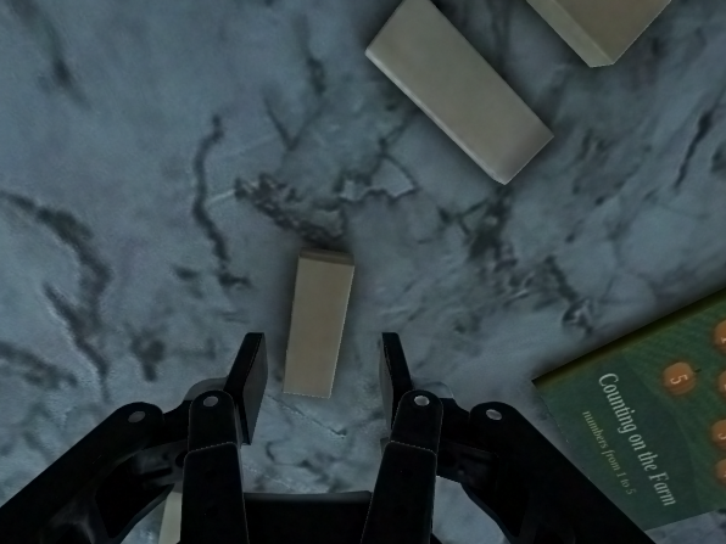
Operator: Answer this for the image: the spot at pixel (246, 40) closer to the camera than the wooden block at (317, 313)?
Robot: yes
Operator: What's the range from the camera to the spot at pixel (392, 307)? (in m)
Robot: 0.201
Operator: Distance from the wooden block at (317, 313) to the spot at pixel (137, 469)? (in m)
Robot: 0.096
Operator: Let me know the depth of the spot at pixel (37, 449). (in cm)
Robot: 22.5
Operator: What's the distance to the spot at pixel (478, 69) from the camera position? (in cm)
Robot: 14.7
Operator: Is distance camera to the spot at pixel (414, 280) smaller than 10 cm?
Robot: no
